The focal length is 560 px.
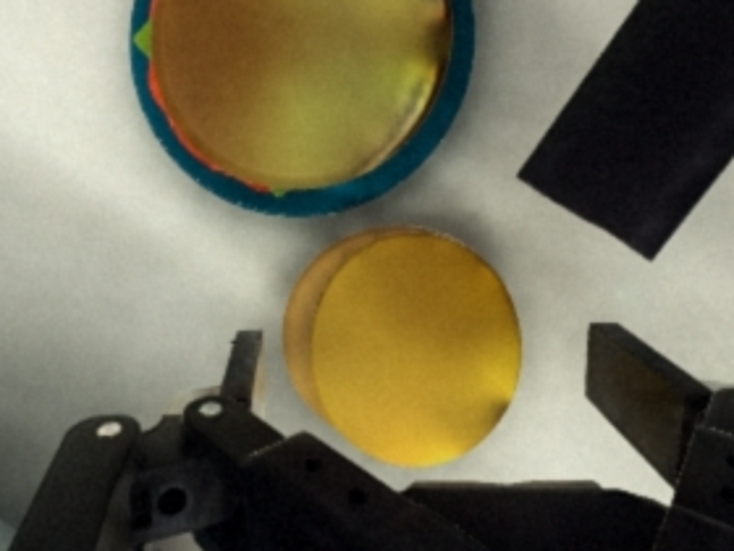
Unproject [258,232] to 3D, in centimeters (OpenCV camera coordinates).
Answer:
(-3.8, -1.5, 17.7)

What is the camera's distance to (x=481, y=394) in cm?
17.4

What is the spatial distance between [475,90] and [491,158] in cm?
2.1

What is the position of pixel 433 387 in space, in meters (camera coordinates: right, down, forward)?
(0.016, 0.030, 0.172)

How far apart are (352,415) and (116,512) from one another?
9.2 cm

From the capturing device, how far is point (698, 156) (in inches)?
7.20

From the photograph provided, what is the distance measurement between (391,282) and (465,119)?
55mm

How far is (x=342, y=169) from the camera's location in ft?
0.410

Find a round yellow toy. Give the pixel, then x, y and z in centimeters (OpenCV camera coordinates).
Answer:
(302,303), at (-2.1, 0.7, 16.4)

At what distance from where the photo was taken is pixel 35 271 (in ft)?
0.569

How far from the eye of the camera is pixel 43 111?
0.514ft

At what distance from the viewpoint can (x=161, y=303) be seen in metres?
0.181

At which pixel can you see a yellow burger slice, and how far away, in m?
(423, 329), 0.166 m

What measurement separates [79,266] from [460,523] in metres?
0.144

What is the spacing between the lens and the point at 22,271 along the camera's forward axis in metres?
0.173

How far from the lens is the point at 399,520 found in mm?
79
